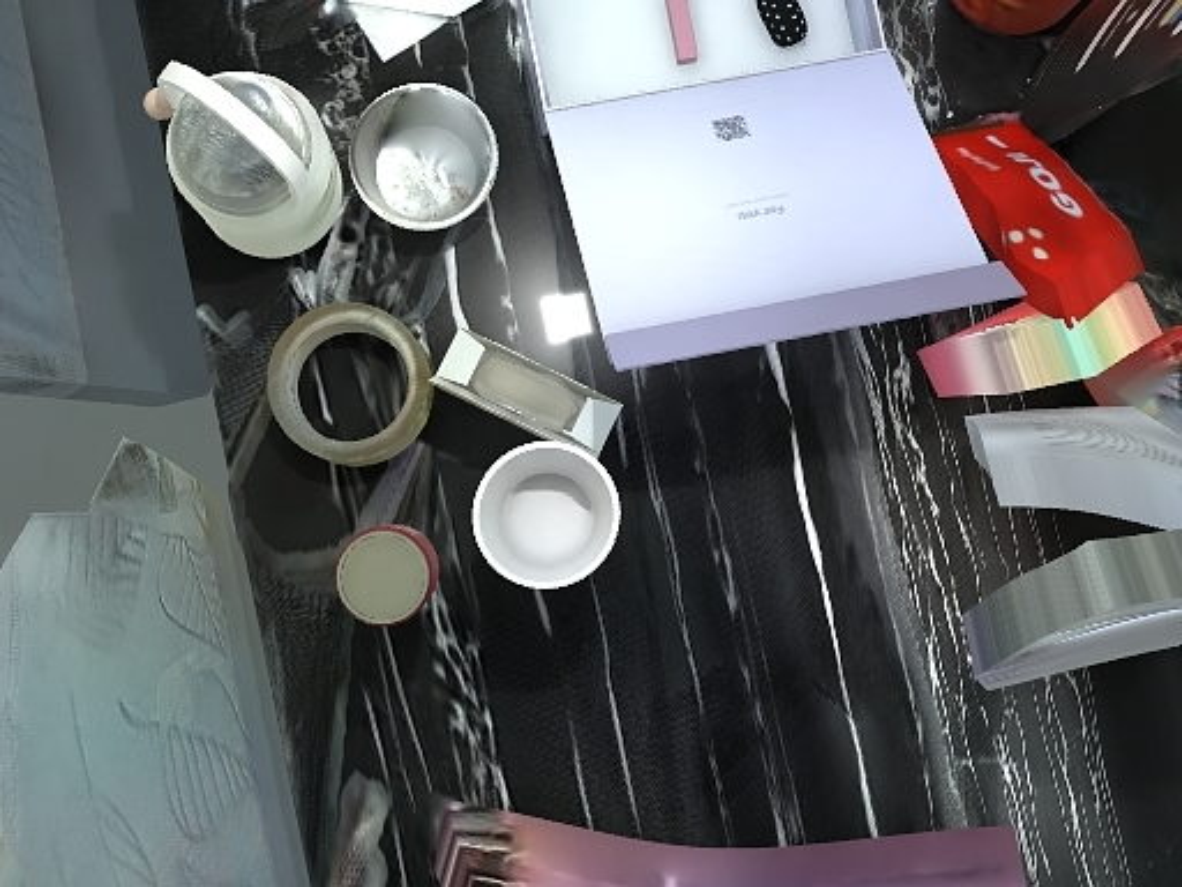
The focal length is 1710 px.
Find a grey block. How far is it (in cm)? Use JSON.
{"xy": [1125, 585], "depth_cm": 84.1}
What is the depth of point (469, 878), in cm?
104.4
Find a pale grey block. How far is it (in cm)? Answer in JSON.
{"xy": [1019, 463], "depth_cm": 92.3}
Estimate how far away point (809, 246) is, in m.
0.99
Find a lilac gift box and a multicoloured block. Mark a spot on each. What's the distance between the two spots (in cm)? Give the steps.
Lilac gift box: pixel (864, 202), depth ≈ 101.1 cm
Multicoloured block: pixel (1058, 354), depth ≈ 99.5 cm
Offset across the image ≈ 14.3 cm
Depth offset = 101.1 − 99.5 = 1.6 cm
Straight-line distance = √(offset across the image² + depth offset²) = √(14.3² + 1.6²) = 14.4 cm
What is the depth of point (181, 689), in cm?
105.6
